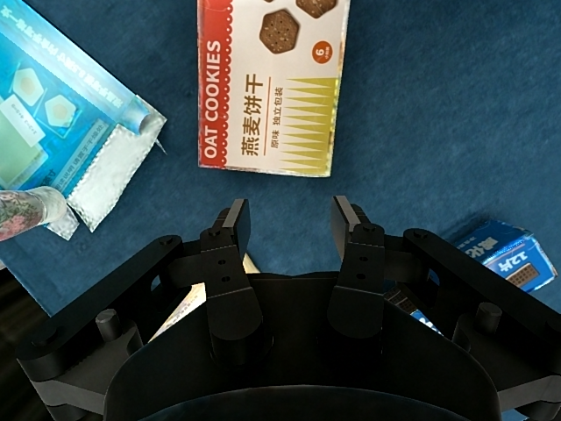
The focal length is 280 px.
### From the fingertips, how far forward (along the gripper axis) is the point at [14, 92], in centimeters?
11.5 cm.

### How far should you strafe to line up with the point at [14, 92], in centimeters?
Left 23.7 cm.

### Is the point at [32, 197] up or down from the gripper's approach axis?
Down.

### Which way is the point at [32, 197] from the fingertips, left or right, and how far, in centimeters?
Left 21.2 cm.

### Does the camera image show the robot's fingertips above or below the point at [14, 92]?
Below.

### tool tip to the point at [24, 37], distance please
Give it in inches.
10.7 in.

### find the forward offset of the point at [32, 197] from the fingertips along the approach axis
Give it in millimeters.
70 mm.

